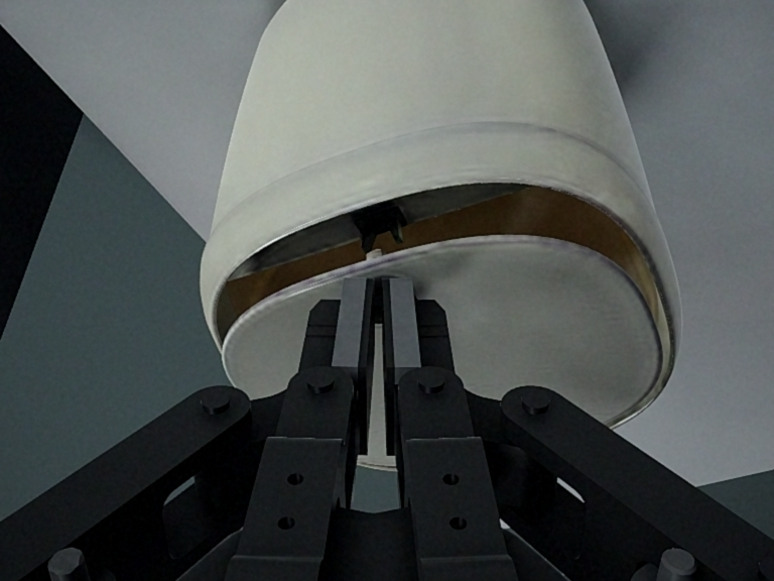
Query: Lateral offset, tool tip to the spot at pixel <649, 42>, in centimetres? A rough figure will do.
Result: Approximately 10 cm to the right.
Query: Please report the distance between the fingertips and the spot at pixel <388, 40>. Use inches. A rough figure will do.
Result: I'd put it at 3 in.
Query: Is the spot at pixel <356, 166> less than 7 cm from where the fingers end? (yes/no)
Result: Yes.
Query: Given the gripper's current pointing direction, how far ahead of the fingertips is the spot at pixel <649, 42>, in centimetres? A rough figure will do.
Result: Approximately 16 cm.
